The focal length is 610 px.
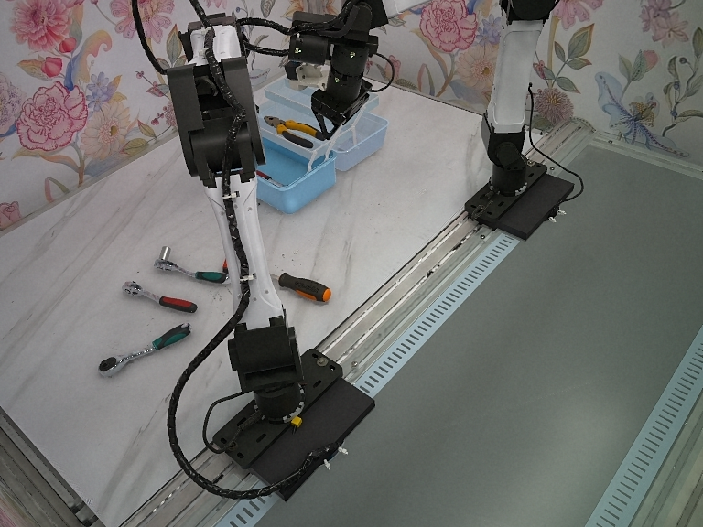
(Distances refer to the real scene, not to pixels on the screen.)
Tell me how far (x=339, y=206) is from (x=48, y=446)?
651 mm

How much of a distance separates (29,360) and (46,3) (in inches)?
26.62

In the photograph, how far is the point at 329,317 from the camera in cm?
100.7

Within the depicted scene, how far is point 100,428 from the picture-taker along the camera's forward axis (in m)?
0.888

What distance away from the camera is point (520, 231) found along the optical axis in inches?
43.04

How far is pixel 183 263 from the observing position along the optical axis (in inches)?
44.55

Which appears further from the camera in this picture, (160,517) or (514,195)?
(514,195)

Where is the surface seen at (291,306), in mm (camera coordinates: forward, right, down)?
(1033, -101, 72)

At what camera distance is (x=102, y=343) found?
1006mm

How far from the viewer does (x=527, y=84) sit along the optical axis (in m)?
1.005

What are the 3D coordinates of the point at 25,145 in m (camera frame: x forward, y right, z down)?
(1.244, -0.661, -0.238)

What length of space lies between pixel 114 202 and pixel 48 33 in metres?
0.345

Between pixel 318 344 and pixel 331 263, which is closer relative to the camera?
pixel 318 344

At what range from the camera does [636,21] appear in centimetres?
115.6

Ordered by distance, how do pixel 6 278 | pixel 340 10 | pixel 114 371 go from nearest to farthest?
1. pixel 114 371
2. pixel 6 278
3. pixel 340 10

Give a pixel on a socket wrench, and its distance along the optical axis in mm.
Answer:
(163,260), 1102 mm

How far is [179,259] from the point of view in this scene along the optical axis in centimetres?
114.2

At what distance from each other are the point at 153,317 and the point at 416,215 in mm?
515
